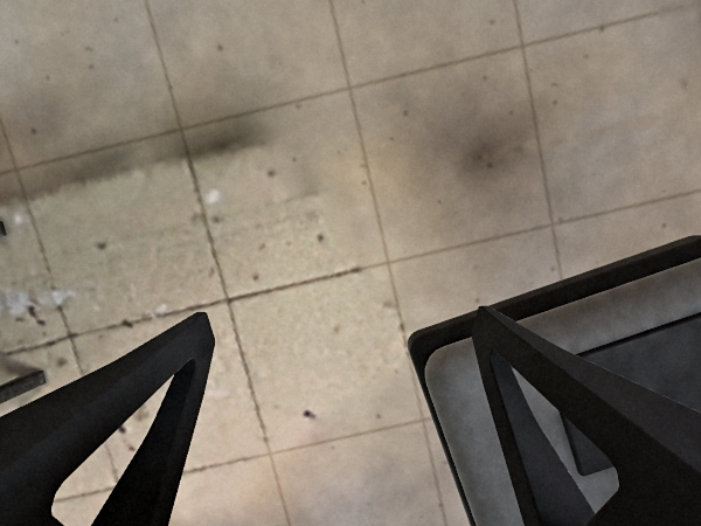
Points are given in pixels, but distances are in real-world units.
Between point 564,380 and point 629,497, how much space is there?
2.1cm

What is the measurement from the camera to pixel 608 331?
1.287ft

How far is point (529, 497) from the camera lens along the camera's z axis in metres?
0.08

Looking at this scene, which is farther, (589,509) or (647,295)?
(647,295)

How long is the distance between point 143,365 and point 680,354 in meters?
0.53

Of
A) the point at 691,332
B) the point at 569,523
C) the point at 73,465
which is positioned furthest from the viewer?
the point at 691,332

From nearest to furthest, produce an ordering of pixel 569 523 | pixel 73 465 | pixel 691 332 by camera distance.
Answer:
pixel 73 465
pixel 569 523
pixel 691 332

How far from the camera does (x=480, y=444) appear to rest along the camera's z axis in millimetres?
407

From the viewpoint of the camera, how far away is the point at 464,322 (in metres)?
0.50

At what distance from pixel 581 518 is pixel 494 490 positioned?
0.42 m

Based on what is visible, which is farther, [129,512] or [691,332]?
[691,332]

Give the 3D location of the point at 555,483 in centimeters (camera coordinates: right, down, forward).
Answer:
(5.3, 5.7, 8.5)

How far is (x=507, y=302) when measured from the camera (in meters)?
0.51

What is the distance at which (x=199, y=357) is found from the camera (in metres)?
0.10

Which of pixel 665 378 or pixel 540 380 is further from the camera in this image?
pixel 665 378

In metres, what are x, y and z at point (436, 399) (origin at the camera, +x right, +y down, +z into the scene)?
(0.110, 0.174, 0.426)

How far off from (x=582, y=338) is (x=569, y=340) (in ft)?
0.05

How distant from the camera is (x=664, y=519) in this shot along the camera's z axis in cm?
4.9

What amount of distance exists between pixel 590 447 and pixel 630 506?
1.495 ft

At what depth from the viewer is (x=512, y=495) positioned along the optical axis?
1.351 feet

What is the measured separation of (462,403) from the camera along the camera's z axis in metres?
0.40

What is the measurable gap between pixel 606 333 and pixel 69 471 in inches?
19.17

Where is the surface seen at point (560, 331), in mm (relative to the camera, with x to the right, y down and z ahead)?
(255, 84, 404)
